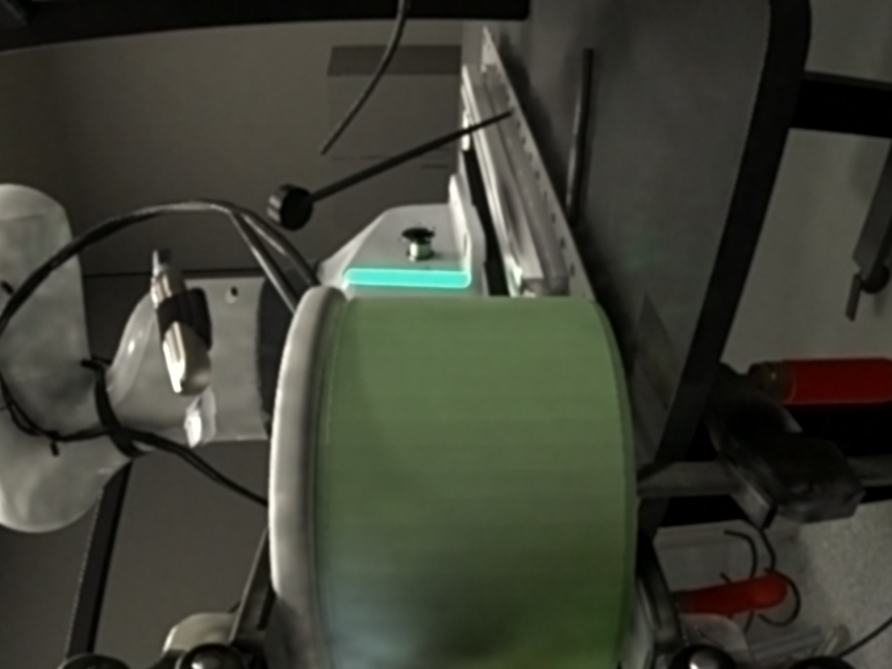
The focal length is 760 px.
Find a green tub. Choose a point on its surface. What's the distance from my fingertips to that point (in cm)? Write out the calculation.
Where the fingertips would meet: pixel (457, 542), depth ≈ 16.3 cm
Green tub: pixel (484, 412), depth ≈ 14.1 cm
Ahead = object depth − fingertip depth = 14.1 − 16.3 = -2.2 cm
Right of the fingertips ≈ 0.5 cm
Down from the fingertips ≈ -3.1 cm
Total distance = √(ahead² + right² + down²) = √((-2.2)² + 0.5² + (-3.1)²) = 3.8 cm
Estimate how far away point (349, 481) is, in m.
0.14
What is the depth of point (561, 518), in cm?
13.4
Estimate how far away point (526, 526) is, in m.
0.13
